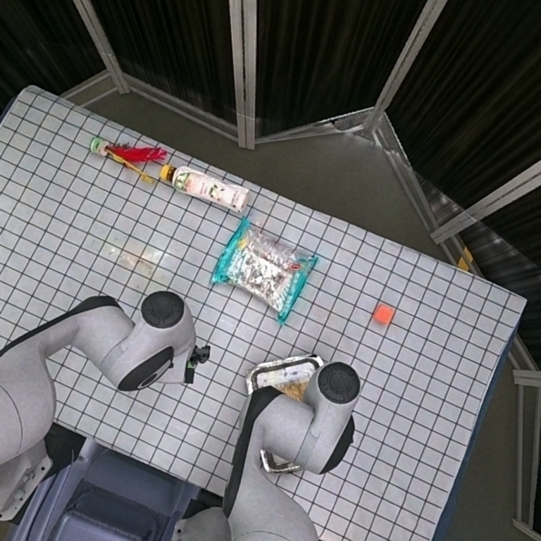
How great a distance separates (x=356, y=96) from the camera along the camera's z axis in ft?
6.062

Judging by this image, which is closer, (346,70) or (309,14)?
(309,14)

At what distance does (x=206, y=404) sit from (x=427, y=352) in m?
0.543

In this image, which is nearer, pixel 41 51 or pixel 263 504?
pixel 263 504

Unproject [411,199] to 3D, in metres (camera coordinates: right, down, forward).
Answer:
(0.553, -0.277, 2.092)

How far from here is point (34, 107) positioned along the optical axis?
1.346 meters

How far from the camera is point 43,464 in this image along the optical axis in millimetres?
1211

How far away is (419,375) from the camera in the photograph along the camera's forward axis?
1.281 m

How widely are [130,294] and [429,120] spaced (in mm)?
1070

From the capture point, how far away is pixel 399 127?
74.96 inches

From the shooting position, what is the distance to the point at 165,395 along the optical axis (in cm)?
125.3

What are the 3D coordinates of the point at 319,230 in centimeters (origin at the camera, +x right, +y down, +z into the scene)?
(12.1, -9.9, 132.5)

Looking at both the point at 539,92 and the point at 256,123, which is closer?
the point at 539,92

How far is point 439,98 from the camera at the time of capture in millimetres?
1579

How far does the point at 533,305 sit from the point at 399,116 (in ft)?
2.536

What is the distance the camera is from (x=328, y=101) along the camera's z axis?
6.028 feet

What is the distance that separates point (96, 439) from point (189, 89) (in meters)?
1.184
